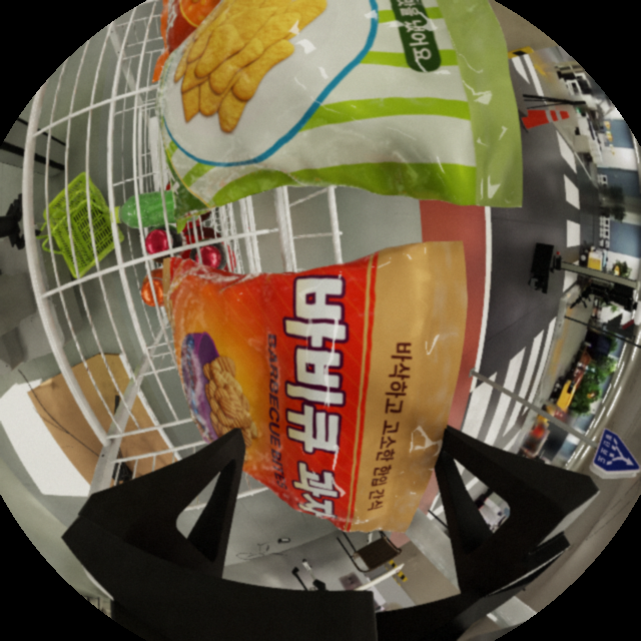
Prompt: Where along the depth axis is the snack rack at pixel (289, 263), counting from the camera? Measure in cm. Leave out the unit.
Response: 21.5

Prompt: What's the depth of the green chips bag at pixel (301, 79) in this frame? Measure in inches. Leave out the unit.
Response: 2.0

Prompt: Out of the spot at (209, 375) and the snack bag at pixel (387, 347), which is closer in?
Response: snack bag at pixel (387, 347)

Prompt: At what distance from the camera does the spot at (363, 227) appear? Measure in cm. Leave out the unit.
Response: 124.4

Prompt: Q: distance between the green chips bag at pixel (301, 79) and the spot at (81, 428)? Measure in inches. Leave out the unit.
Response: 66.1

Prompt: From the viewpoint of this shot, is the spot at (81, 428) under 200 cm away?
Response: Yes.

